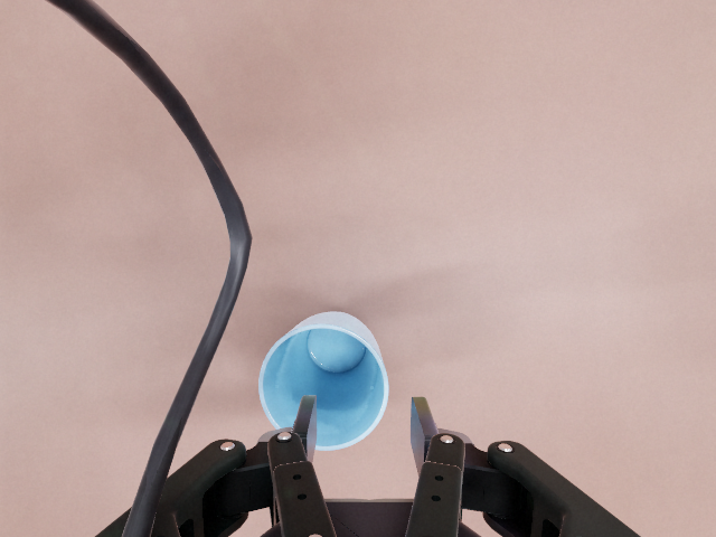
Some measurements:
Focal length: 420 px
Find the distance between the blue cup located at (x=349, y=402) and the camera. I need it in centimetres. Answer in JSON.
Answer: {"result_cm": 31.0}
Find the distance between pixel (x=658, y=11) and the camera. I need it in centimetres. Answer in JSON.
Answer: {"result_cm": 33.1}
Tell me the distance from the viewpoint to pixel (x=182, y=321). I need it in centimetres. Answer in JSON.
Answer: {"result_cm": 36.2}
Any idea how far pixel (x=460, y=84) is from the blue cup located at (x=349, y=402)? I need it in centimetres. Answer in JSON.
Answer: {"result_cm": 26.3}
